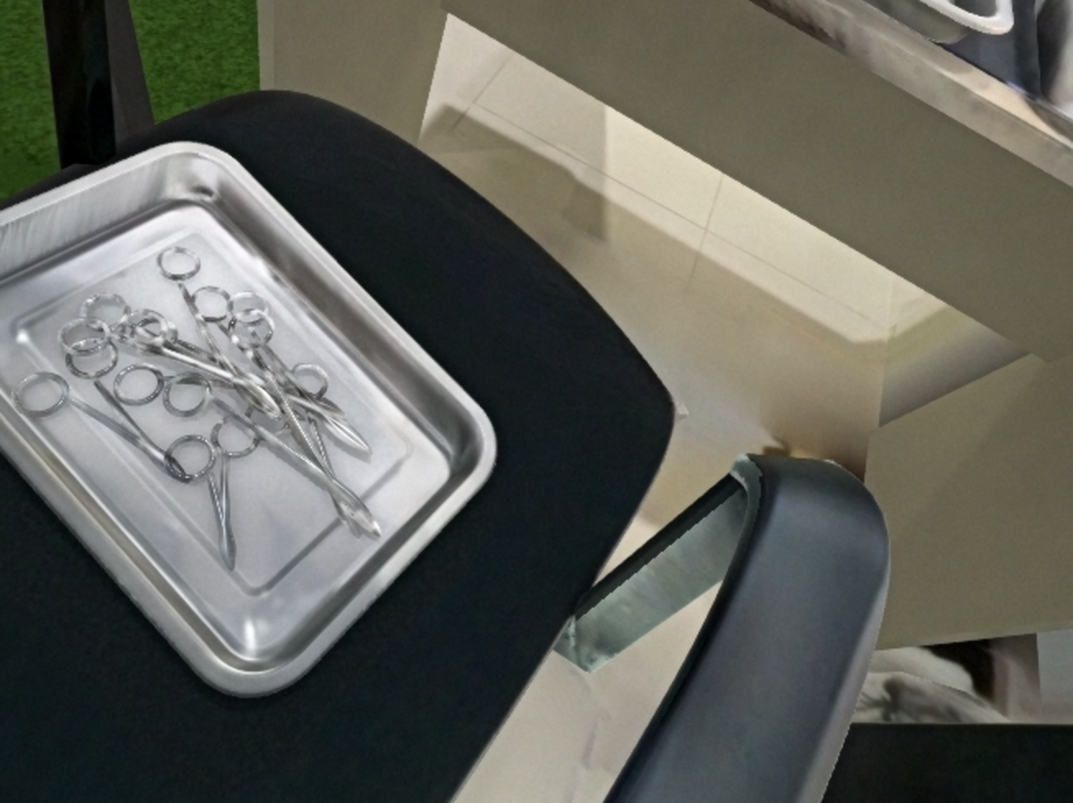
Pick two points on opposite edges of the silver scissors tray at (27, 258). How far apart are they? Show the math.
Actual span ≈ 31.9 cm
Edge pixels: (13, 206), (386, 589)
Span in pixels = sqrt((386 - 13)^2 + (589 - 206)^2) = 535 px
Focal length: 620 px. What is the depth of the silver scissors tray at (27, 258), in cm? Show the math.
Distance from the camera = focal length * actual span / span in pixels = 620 * 31.9 / 535 = 37.0 cm
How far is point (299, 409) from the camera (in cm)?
40.9
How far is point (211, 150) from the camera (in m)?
0.439
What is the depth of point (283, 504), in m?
0.380
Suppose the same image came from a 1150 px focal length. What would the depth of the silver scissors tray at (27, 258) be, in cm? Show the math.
Distance from the camera = focal length * actual span / span in pixels = 1150 * 31.9 / 535 = 68.6 cm
